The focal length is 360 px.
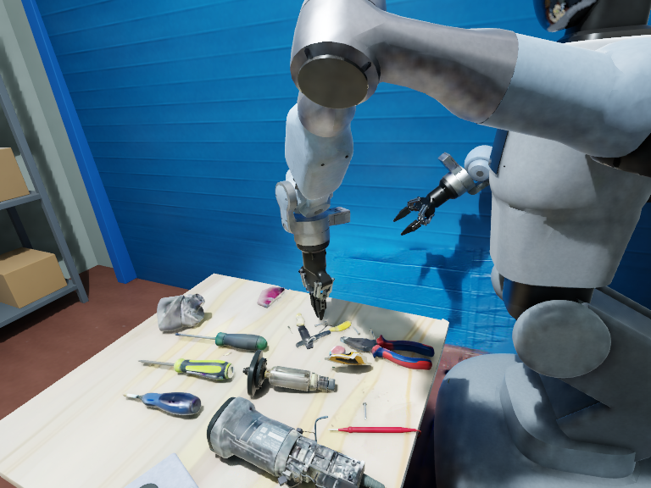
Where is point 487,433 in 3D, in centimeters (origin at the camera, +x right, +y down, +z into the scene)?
(36.9, 43.1, 82.3)

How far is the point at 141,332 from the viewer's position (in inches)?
33.80

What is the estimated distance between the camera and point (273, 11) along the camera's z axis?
1.179 metres

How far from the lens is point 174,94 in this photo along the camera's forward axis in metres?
1.490

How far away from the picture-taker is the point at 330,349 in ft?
2.494

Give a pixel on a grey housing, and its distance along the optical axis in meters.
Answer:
(189, 311), 0.844 meters

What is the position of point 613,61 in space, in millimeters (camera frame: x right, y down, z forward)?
(270, -171, 339)

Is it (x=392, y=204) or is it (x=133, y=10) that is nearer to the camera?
(x=392, y=204)

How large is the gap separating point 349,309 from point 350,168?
0.605 metres

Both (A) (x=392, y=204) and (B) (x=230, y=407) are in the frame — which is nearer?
(B) (x=230, y=407)

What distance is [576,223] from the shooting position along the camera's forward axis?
556mm

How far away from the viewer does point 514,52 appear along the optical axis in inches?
12.99

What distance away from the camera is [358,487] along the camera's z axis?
499 millimetres

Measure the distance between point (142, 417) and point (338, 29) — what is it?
2.200ft

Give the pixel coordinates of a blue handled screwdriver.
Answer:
(184, 401)

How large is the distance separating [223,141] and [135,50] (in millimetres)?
509

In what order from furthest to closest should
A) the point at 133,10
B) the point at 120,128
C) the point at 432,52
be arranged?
the point at 120,128 > the point at 133,10 > the point at 432,52

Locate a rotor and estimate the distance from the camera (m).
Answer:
(278, 378), 0.648 m

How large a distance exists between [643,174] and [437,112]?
0.801 meters

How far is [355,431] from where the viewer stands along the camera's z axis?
573 mm
